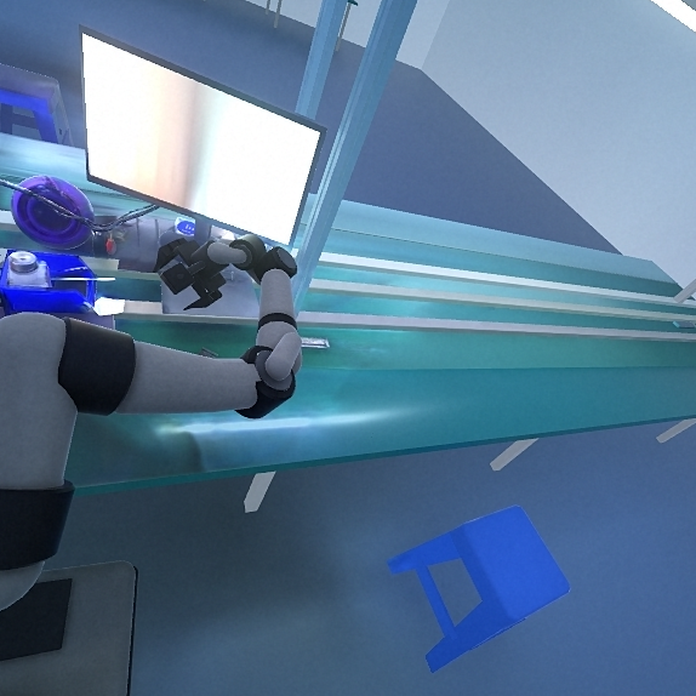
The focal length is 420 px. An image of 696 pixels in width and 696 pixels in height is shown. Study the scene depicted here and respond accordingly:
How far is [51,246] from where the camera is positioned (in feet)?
3.21

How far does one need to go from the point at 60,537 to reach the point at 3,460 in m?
0.09

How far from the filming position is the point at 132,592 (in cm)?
106.8

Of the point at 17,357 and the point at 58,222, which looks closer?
the point at 17,357

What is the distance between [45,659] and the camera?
0.91 meters

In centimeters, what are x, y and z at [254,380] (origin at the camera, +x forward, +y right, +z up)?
(53.9, -13.0, -4.2)

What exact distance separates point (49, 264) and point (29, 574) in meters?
0.74

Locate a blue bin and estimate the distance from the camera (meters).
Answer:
(75, 304), 0.871 meters

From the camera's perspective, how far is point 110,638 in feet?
3.19

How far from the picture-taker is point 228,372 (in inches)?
20.05

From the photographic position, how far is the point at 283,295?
70.8cm

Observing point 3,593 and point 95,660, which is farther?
point 95,660

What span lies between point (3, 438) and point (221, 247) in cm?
50.1

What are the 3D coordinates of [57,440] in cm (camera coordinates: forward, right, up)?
(36.8, -26.3, -8.2)

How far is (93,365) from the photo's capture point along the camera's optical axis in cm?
38.3

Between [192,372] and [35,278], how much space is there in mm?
587

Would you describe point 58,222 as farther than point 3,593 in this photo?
Yes

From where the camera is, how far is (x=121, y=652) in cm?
96.7
